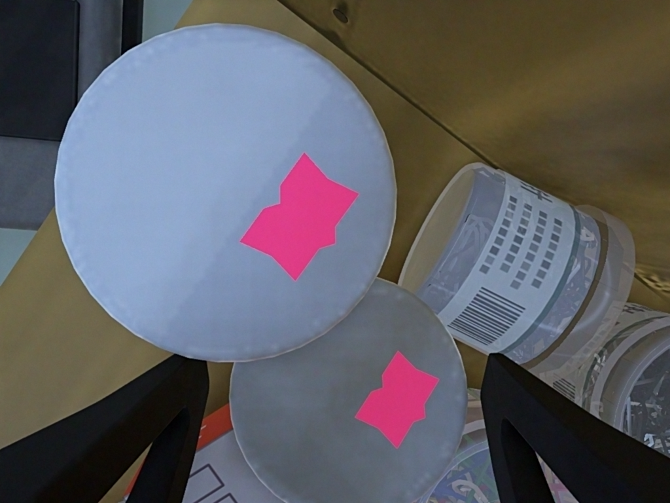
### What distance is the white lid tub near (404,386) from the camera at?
11.1 centimetres

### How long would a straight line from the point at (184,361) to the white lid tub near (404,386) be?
5.1 centimetres

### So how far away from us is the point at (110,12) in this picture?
69.1 centimetres

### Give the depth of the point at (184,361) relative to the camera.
9.6 centimetres

